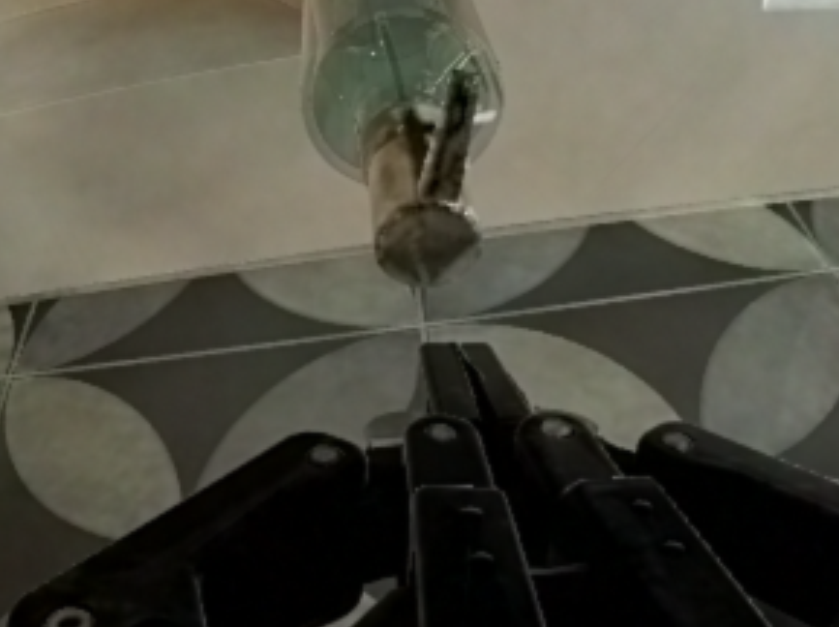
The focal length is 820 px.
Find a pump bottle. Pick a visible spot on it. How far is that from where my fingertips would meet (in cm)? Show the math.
Where the fingertips would meet: pixel (450, 384), depth ≈ 16.9 cm
Pump bottle: pixel (355, 24), depth ≈ 24.9 cm
Forward = object depth - fingertip depth = 24.9 - 16.9 = 8.0 cm
Right of the fingertips ≈ -1.9 cm
Down from the fingertips ≈ -10.5 cm
Straight-line distance = √(forward² + right² + down²) = √(8.0² + (-1.9)² + (-10.5)²) = 13.3 cm
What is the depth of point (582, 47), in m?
0.374
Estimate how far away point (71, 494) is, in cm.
35.9
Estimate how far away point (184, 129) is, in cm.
39.8
